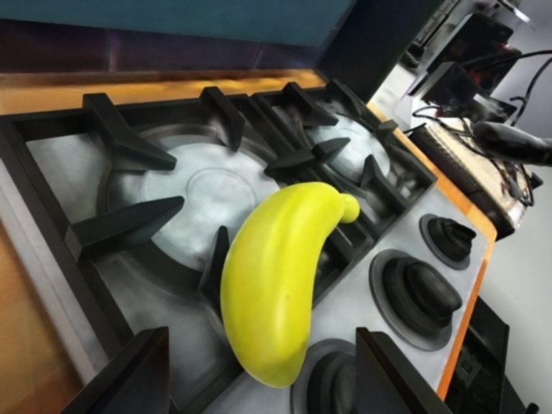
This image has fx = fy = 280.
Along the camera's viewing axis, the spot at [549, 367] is 45.1 inches out.
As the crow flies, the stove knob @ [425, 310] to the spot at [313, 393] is 3.1 inches.
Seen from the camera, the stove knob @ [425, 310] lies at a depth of 5.7 inches.
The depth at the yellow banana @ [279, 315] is 2.9 inches.
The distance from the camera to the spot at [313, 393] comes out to 4.1 inches.
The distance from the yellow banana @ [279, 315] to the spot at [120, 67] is 7.7 inches.
